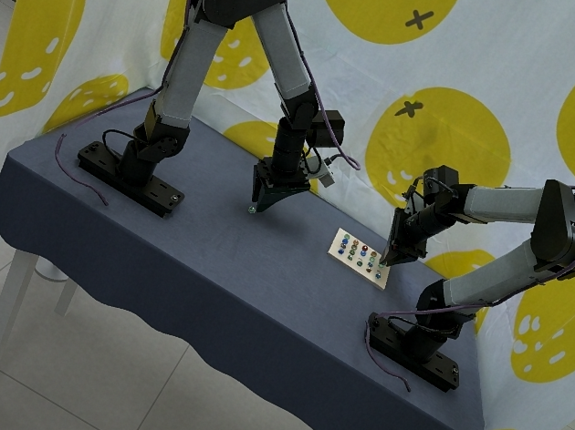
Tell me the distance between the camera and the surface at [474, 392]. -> around 1.11 meters
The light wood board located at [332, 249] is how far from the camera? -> around 1.24 meters
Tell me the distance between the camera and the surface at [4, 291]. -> around 1.17 meters
